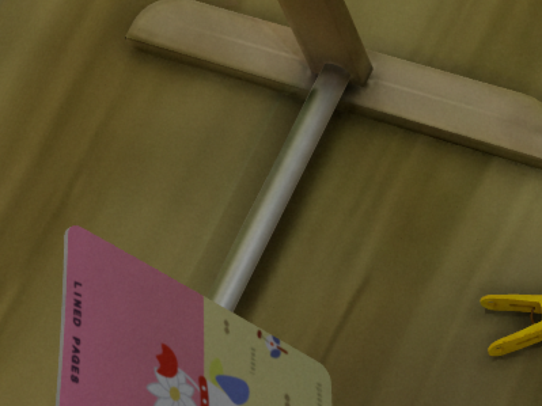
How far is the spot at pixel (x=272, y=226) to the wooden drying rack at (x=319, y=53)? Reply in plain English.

As the crow flies, the spot at pixel (x=272, y=226) to the wooden drying rack at (x=319, y=53) is 0.09 m.

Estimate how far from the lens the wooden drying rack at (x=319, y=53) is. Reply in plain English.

The distance from the camera to the wooden drying rack at (x=319, y=53) is 1.27 m.

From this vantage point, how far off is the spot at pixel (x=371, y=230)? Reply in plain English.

The spot at pixel (x=371, y=230) is at a depth of 1.26 m.

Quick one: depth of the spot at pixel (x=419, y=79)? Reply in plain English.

By my estimate, the spot at pixel (x=419, y=79) is 1.28 m from the camera.

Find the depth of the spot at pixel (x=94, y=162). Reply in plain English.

The spot at pixel (x=94, y=162) has a depth from the camera of 1.31 m.

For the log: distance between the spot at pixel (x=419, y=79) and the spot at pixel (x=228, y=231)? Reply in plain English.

In the real scene, the spot at pixel (x=419, y=79) and the spot at pixel (x=228, y=231) are separated by 0.12 m, point to point.

